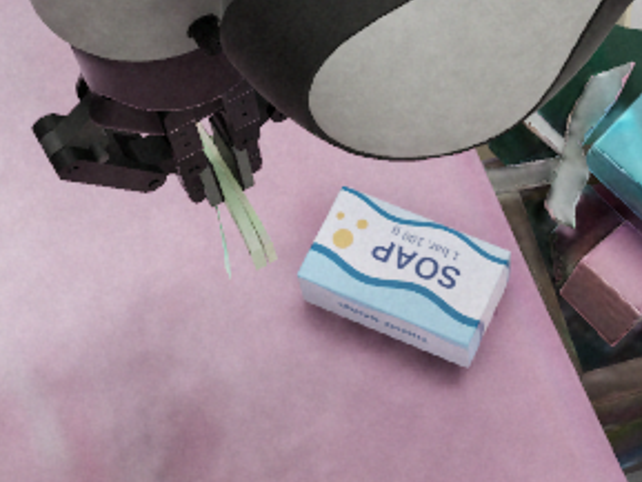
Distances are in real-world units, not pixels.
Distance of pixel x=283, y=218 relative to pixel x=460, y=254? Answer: 11.0cm
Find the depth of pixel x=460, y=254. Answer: 84.5cm
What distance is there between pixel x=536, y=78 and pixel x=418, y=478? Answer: 44.7cm
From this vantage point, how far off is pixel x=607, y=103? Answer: 135.0cm
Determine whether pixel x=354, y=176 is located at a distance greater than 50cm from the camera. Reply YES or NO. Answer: YES
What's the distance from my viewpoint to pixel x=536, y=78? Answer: 42.2cm
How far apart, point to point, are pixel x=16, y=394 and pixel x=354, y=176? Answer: 21.3cm
